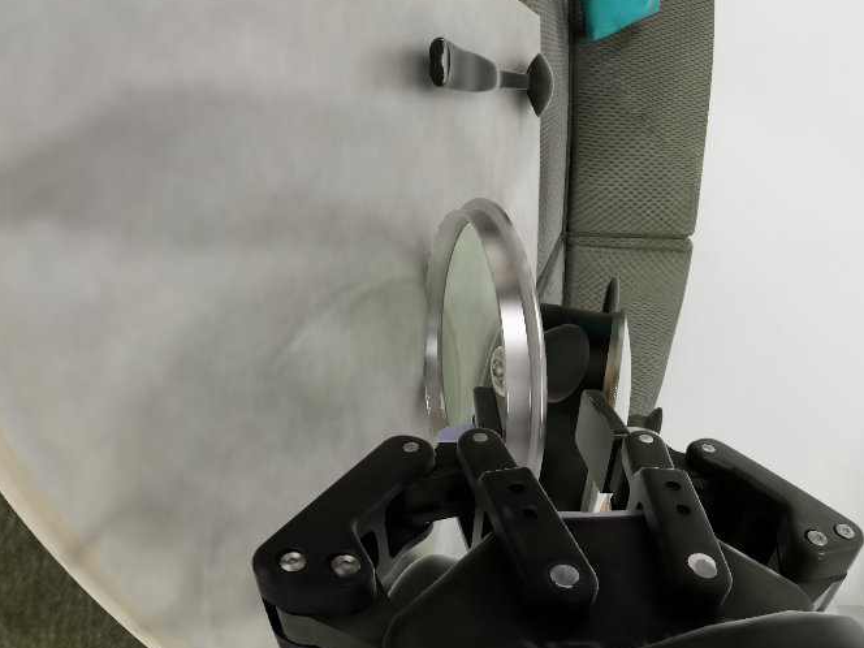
(1) Looking through the wrist camera, do I go up or down to face the big black spoon head-on?
1. down
2. up
Solution: 2.
(2) Would the gripper have to move left or right to meet the big black spoon?
1. right
2. left
Solution: 2.
(3) What's the range from the camera to the big black spoon?
1. 12 inches
2. 4 inches
3. 6 inches
4. 8 inches
Solution: 4.
